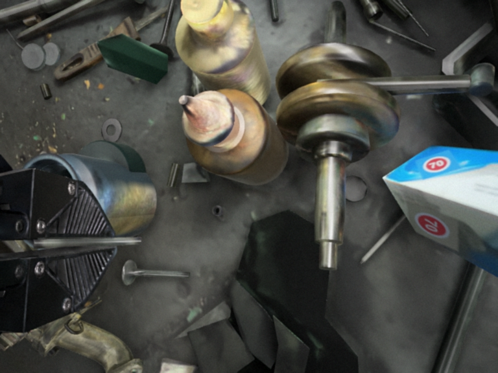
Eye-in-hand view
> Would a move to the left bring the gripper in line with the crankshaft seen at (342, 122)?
no
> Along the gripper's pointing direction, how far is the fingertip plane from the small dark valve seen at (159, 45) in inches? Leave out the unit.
4.5
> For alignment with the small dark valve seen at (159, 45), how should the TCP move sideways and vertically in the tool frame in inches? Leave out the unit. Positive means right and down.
(0.0, -6.9)
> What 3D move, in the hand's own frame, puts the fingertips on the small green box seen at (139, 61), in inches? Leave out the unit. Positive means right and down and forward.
(-0.5, -6.0, 3.9)
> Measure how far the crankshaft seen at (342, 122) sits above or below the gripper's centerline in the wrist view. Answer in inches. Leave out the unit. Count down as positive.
-3.0
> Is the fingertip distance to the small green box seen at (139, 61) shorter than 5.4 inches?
no
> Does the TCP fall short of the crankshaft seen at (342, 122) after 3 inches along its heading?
no
